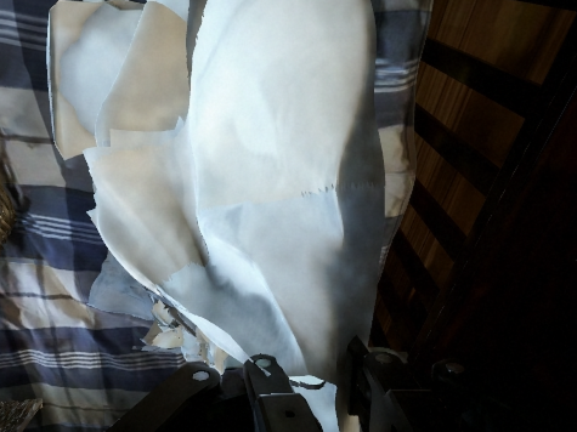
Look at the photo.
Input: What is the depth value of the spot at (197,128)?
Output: Around 17.0 centimetres
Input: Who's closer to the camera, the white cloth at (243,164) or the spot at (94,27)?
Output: The white cloth at (243,164)
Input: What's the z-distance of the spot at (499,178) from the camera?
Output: Around 51.3 centimetres
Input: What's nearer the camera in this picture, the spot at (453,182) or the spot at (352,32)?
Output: The spot at (352,32)
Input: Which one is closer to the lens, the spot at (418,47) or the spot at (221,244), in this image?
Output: The spot at (221,244)
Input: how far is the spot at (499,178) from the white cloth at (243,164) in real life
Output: Around 44.9 centimetres
